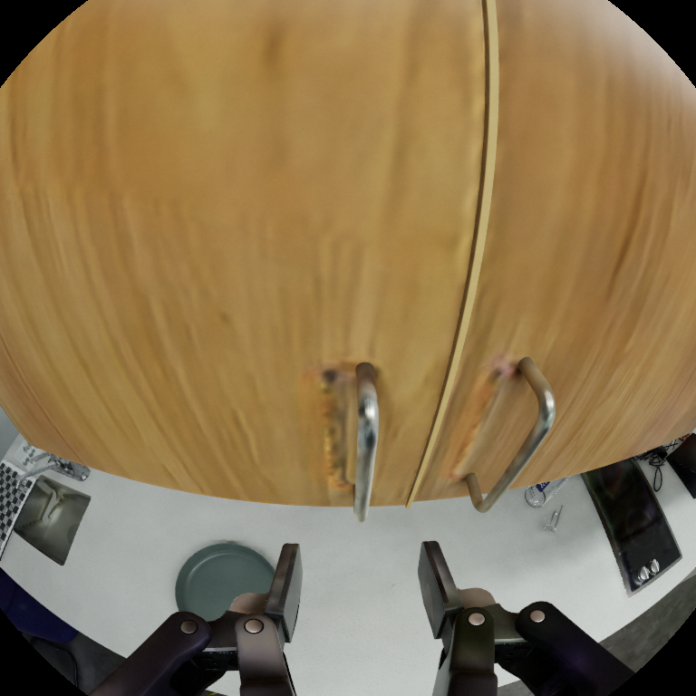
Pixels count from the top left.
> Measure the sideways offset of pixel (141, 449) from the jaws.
15.6cm left
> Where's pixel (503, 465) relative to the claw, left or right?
right
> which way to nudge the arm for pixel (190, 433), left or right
left
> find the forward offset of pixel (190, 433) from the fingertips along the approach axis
5.8cm
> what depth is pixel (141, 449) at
17.3cm
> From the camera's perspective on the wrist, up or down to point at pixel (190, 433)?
up
